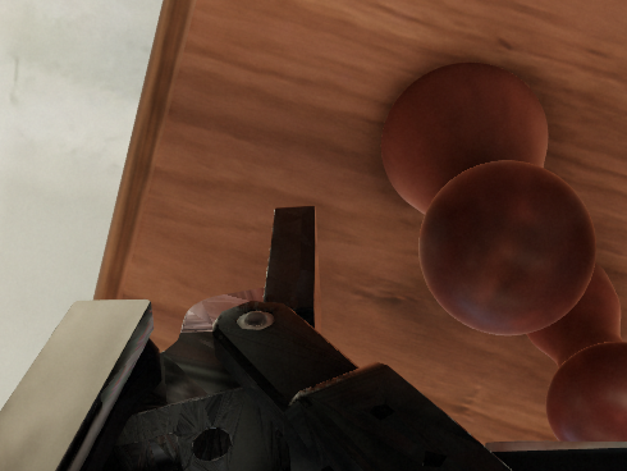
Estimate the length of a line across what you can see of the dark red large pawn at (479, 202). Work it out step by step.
True size ≈ 2.5 cm
Edge pixels: (419, 229), (550, 171)
Size in the image = sqrt((550 - 419)^2 + (229 - 171)^2) = 143 px
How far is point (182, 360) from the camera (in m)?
0.12
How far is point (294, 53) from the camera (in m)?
0.21
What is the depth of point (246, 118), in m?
0.22
